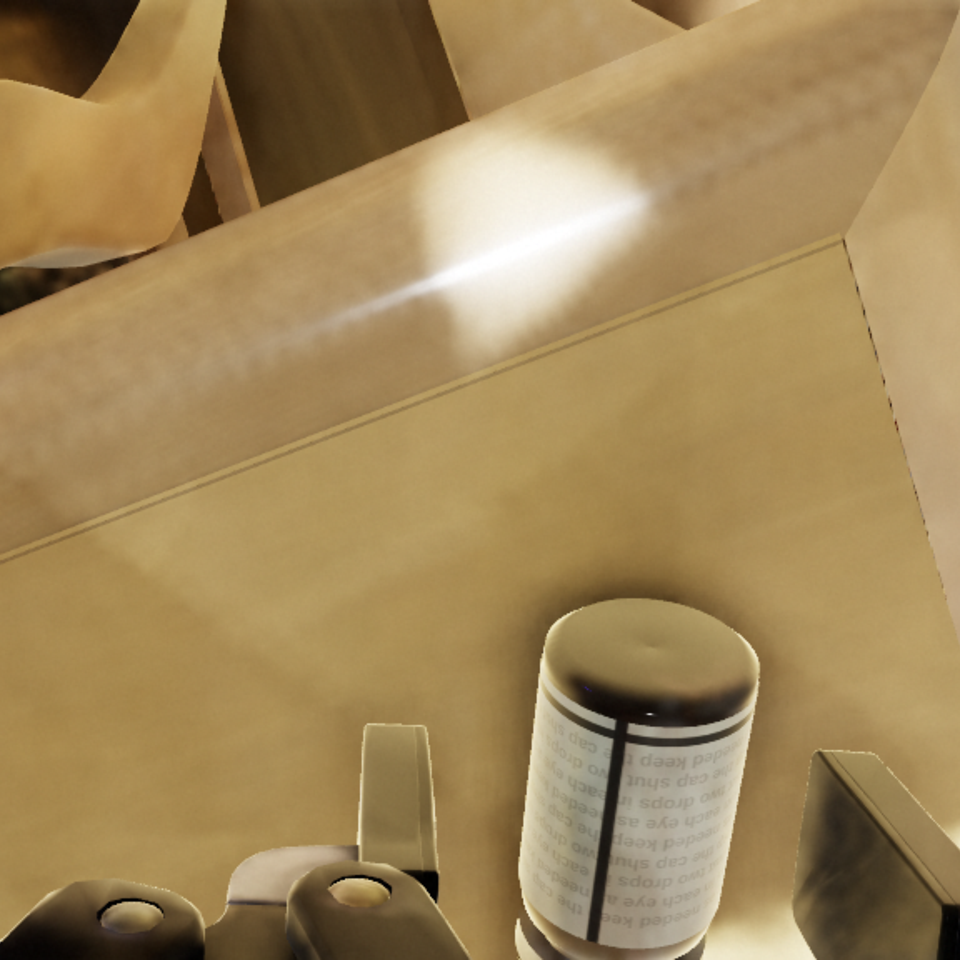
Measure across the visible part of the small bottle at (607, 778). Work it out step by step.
Physical span ≈ 2.5 cm
Edge pixels: (530, 770), (738, 793)
Apparent span = √((738 − 530)² + (793 − 770)²) = 209 px
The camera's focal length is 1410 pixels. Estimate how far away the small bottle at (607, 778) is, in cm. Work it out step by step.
Depth = focal length × physical span / apparent span = 1410 × 2.5 / 209 = 16.9 cm
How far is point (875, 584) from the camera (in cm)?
18.0
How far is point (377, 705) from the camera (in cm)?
18.8
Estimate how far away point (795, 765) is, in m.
0.191
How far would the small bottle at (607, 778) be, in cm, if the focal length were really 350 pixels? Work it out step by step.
Depth = focal length × physical span / apparent span = 350 × 2.5 / 209 = 4.2 cm
